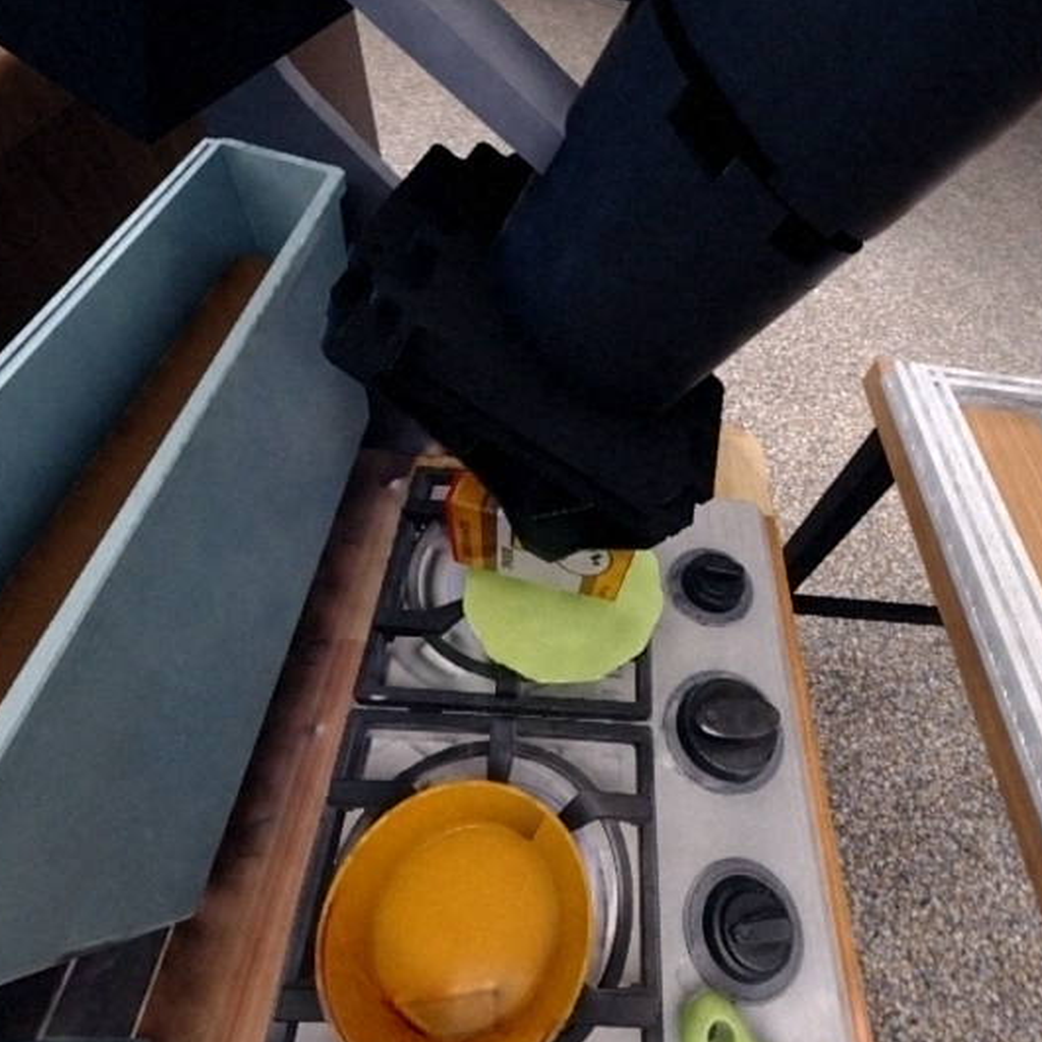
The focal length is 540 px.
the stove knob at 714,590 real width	3.3 centimetres
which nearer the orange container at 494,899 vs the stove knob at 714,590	the orange container
